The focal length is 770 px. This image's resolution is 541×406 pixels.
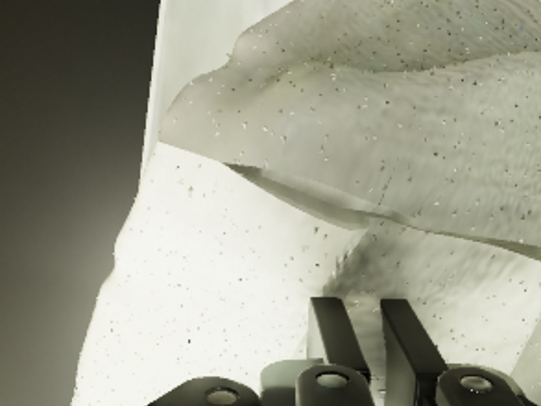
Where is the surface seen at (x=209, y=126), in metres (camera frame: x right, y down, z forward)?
(-0.013, -0.016, 0.165)

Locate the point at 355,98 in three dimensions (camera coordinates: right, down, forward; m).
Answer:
(0.017, -0.021, 0.161)

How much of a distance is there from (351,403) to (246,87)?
81mm

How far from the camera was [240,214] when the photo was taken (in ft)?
0.533

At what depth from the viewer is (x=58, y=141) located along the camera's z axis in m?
0.611

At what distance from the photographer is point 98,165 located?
0.607 m

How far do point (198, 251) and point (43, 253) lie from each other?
0.498 metres

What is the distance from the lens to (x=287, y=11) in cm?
18.6

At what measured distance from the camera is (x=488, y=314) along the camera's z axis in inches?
6.78

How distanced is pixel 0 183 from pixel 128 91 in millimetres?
143

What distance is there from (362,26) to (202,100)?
51 mm

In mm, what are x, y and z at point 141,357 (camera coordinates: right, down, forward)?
(-34, 40, 197)

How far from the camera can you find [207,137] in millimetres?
164

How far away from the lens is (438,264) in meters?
0.167

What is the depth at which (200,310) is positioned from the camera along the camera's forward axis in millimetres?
184

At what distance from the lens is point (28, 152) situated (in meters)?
0.619
